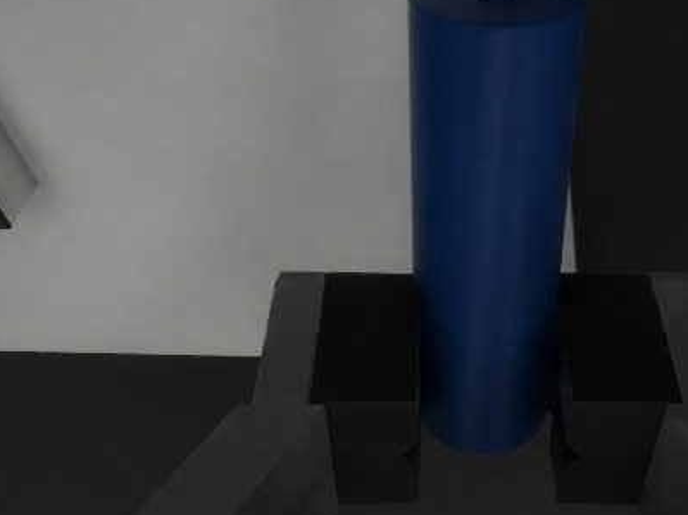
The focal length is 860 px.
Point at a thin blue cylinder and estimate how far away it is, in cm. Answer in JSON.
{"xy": [500, 55], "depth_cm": 6.7}
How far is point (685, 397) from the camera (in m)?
0.075
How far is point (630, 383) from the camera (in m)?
0.077
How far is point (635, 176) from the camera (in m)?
0.169
